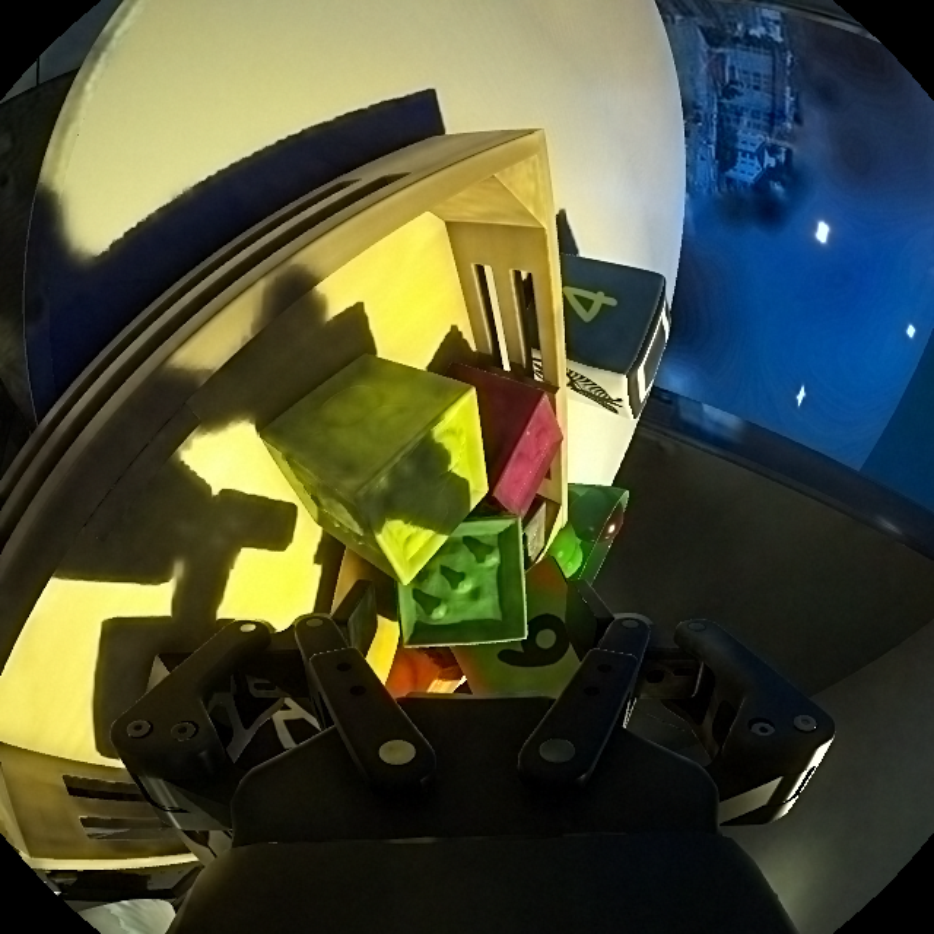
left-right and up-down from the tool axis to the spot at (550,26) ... Right: 5.0 cm; up: 31.9 cm.
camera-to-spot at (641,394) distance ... 25.6 cm.
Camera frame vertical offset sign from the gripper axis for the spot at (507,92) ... Up.
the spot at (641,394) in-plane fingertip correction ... Right: 11.6 cm; up: 8.7 cm.
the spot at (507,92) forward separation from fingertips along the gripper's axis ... 2.0 cm.
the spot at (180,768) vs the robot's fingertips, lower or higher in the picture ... Lower.
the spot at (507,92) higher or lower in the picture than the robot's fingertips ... Higher.
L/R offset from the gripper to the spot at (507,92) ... Right: 1.9 cm.
